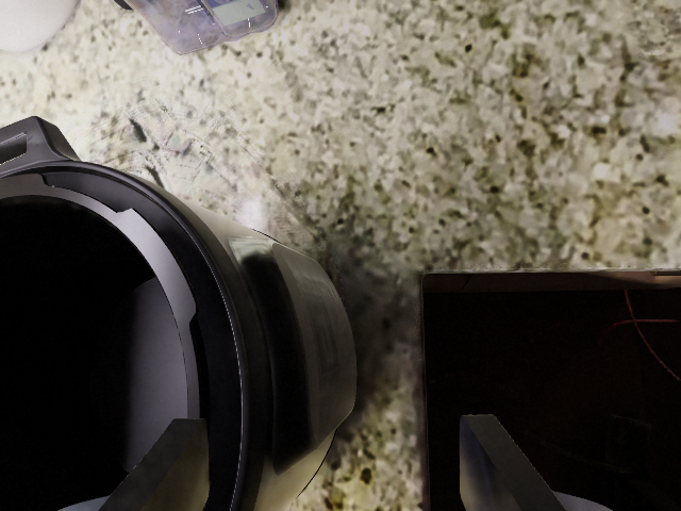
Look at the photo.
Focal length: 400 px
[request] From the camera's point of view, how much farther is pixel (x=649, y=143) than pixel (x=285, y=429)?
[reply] 14 centimetres.
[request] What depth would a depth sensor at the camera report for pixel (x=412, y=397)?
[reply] 32 centimetres.
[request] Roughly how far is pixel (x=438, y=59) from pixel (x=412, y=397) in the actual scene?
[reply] 30 centimetres.
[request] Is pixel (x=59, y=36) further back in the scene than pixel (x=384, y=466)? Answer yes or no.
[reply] Yes.
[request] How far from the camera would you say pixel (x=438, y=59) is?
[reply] 36 centimetres.
